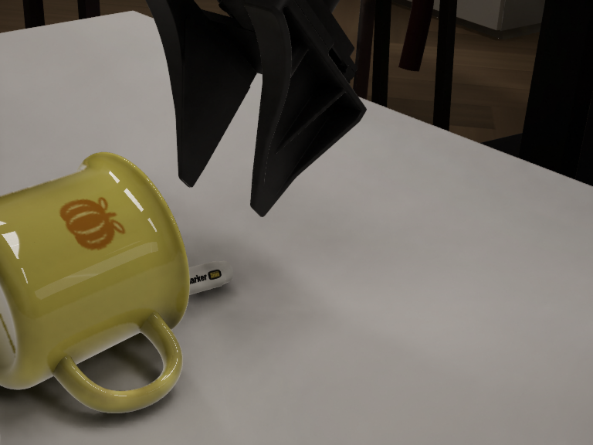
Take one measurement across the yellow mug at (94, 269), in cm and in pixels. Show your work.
Real size ≈ 12.8 cm
Edges: (94, 153), (94, 410)
Apparent size = 410 − 153 = 257 px
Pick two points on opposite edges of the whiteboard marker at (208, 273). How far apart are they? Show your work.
Real size ≈ 1.4 cm
Edges: (206, 263), (212, 288)
Apparent size = √((212 − 206)² + (288 − 263)²) = 26 px
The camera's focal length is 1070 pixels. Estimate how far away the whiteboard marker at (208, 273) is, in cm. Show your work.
Depth = focal length × real size / apparent size = 1070 × 1.4 / 26 = 57.6 cm
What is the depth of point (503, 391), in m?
0.530
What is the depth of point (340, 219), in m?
0.695
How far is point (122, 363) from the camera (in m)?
0.531
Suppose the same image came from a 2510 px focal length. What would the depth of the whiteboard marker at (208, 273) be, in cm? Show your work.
Depth = focal length × real size / apparent size = 2510 × 1.4 / 26 = 135.2 cm
